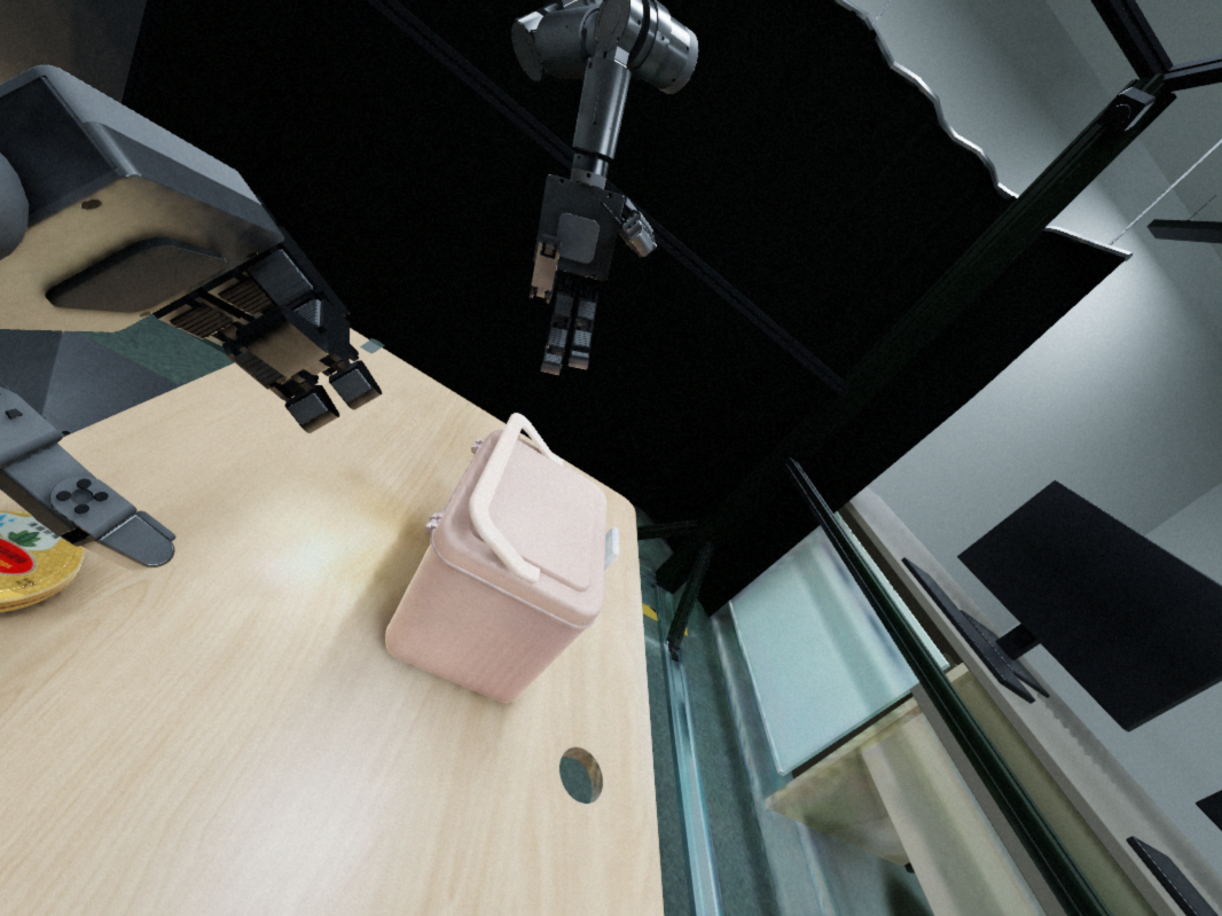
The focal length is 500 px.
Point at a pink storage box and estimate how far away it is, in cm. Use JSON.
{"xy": [464, 602], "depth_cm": 40.2}
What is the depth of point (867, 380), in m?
1.54
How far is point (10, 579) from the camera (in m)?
0.30
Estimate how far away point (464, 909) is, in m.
0.33
